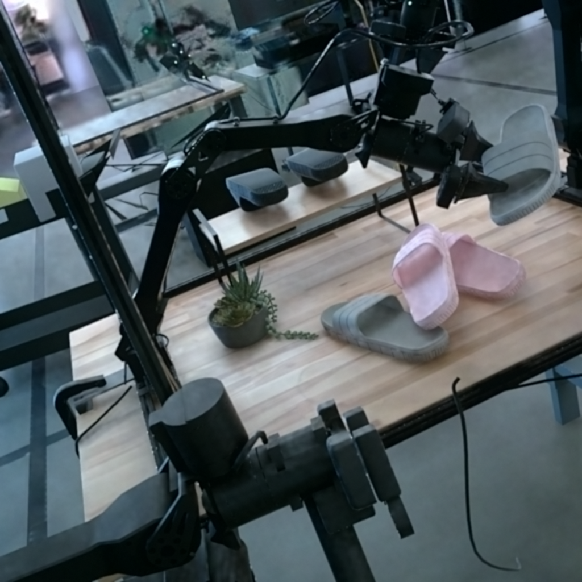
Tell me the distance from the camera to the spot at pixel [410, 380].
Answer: Roughly 1.05 meters.
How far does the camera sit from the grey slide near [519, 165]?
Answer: That's 0.99 meters.
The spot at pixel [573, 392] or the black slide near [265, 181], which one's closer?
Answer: The black slide near [265, 181], I think.
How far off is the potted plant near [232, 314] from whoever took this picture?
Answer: The camera is 1.25 meters from the potted plant near [232, 314].
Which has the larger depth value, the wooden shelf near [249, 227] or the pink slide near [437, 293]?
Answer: the wooden shelf
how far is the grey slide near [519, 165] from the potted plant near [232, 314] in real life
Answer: approx 0.54 meters
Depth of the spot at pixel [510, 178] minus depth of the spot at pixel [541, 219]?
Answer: Just about -0.34 meters.
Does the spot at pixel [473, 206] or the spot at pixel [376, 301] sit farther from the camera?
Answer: The spot at pixel [473, 206], it's more distant.
